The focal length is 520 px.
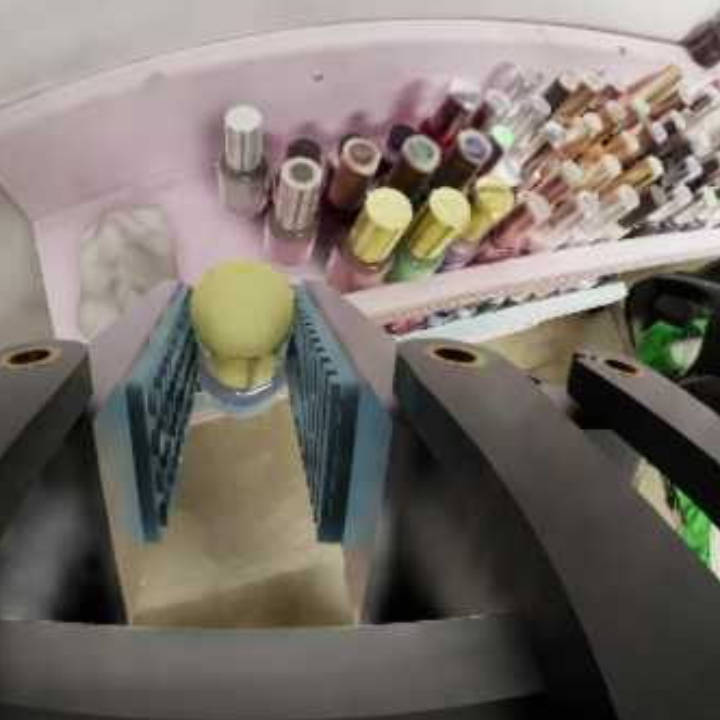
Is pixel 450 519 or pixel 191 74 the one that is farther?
pixel 191 74

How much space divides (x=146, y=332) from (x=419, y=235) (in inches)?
7.62

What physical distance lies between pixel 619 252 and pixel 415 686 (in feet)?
1.174

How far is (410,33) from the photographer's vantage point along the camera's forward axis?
235mm

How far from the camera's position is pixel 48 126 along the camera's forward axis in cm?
19.8

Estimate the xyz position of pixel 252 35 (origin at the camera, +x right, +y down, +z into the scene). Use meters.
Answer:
(-0.041, -0.159, 0.216)

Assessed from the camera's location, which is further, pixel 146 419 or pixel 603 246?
pixel 603 246

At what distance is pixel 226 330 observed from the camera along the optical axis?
9.4 centimetres

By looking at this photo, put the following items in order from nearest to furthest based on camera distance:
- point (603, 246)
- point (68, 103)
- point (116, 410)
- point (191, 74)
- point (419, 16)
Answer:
1. point (116, 410)
2. point (68, 103)
3. point (191, 74)
4. point (419, 16)
5. point (603, 246)

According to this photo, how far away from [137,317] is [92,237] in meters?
0.230

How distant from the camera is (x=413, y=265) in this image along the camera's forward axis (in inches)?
10.37

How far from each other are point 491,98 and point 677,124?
16.0cm

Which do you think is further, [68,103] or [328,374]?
[68,103]

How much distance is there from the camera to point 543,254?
0.304 metres

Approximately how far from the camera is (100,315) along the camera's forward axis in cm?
25.4

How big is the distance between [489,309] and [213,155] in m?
0.313

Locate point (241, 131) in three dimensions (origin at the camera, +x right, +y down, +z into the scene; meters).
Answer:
(-0.047, -0.104, 0.215)

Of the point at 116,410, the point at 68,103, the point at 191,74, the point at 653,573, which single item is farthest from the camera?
the point at 191,74

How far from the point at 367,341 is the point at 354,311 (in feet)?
0.056

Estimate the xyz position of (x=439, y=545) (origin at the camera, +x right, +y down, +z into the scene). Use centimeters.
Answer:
(0.8, 1.7, 4.8)

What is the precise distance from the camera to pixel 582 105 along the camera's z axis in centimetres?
29.9

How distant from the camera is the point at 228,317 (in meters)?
0.095

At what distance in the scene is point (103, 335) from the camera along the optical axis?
6.5 cm
